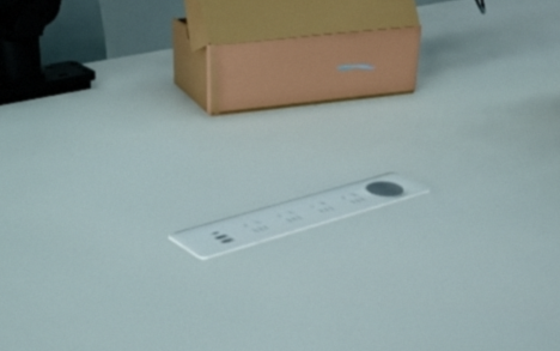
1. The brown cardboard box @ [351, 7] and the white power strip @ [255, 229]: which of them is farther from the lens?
brown cardboard box
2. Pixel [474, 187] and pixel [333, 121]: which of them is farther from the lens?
pixel [333, 121]
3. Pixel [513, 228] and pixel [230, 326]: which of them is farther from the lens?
pixel [513, 228]
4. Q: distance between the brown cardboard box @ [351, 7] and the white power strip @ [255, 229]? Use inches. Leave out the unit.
18.4
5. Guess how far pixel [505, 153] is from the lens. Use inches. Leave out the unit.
50.3
